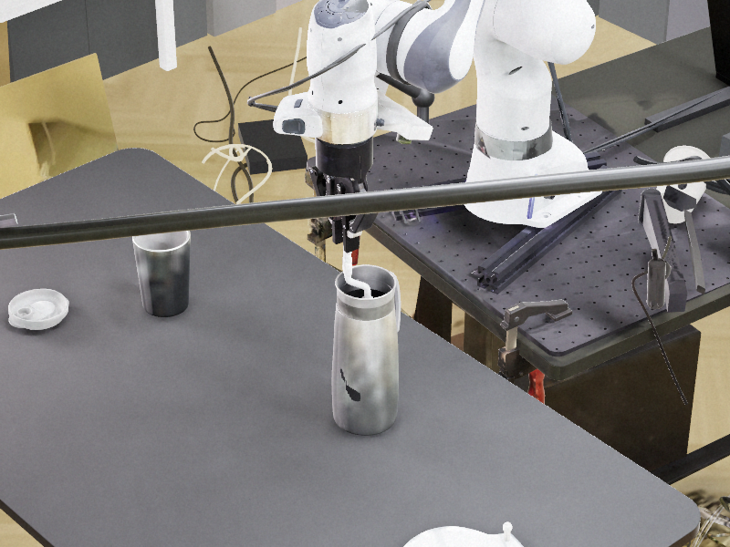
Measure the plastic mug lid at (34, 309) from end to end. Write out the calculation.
True size: about 8.8 cm
Endpoints: (8, 309), (68, 309)
Size in pixels = 68 - 8 = 60 px
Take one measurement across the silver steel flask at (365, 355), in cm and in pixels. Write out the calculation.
True size: about 24.3 cm
Endpoints: (364, 435), (368, 264)
Size in pixels = sqrt((368 - 364)^2 + (435 - 264)^2) = 171 px
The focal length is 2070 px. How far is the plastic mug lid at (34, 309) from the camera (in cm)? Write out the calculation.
Depth = focal length * true size / size in pixels = 2070 * 8.8 / 60 = 303.6 cm
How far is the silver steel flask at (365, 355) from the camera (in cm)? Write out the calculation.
Depth = focal length * true size / size in pixels = 2070 * 24.3 / 171 = 294.2 cm
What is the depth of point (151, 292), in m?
3.064
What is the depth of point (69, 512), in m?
2.722
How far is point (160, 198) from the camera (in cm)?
336.6
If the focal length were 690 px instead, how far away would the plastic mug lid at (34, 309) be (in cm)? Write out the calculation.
Depth = focal length * true size / size in pixels = 690 * 8.8 / 60 = 101.2 cm
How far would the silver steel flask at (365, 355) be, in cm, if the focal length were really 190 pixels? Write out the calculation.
Depth = focal length * true size / size in pixels = 190 * 24.3 / 171 = 27.0 cm
